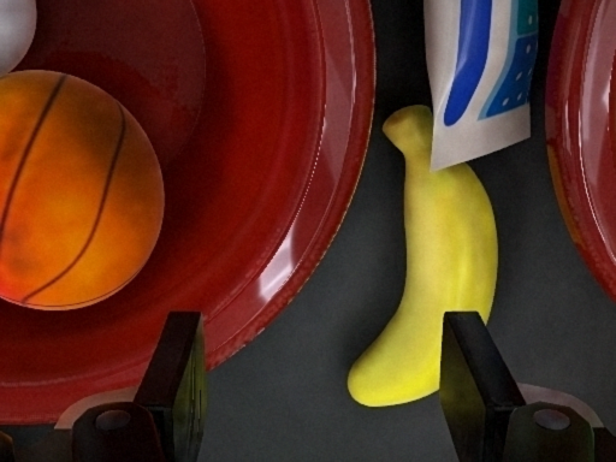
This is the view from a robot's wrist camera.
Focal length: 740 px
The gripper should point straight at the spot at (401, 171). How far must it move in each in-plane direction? right: 26 mm and up: 17 mm
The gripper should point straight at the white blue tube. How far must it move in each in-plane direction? right: 39 mm and up: 57 mm
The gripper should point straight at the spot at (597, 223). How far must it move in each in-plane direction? right: 69 mm and up: 16 mm
